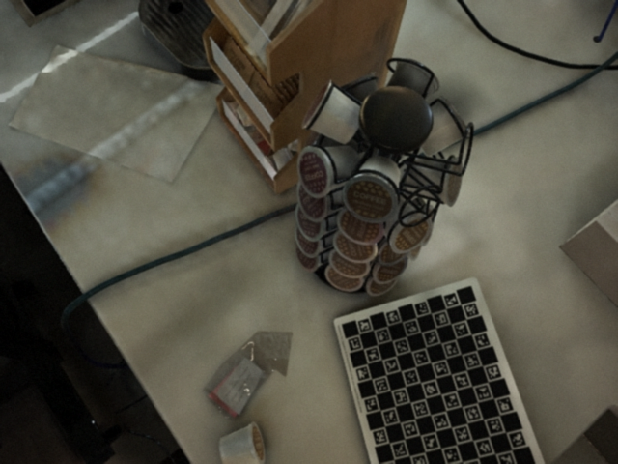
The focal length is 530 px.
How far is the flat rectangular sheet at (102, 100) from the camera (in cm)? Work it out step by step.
True size: about 28.6 cm
Endpoints: (35, 78), (199, 134)
Size in pixels = sqrt((199 - 35)^2 + (134 - 78)^2) = 173 px
Distance = focal length * true size / size in pixels = 530 * 28.6 / 173 = 87.6 cm
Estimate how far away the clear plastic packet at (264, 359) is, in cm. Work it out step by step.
True size: about 13.6 cm
Endpoints: (214, 406), (292, 334)
Size in pixels = sqrt((292 - 214)^2 + (406 - 334)^2) = 106 px
Distance = focal length * true size / size in pixels = 530 * 13.6 / 106 = 68.0 cm
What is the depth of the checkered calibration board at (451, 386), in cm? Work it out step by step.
True size: about 19.9 cm
Endpoints: (358, 415), (510, 369)
Size in pixels = sqrt((510 - 358)^2 + (415 - 369)^2) = 159 px
Distance = focal length * true size / size in pixels = 530 * 19.9 / 159 = 66.3 cm
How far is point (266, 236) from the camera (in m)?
0.783
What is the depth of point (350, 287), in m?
0.684
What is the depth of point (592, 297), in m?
0.766
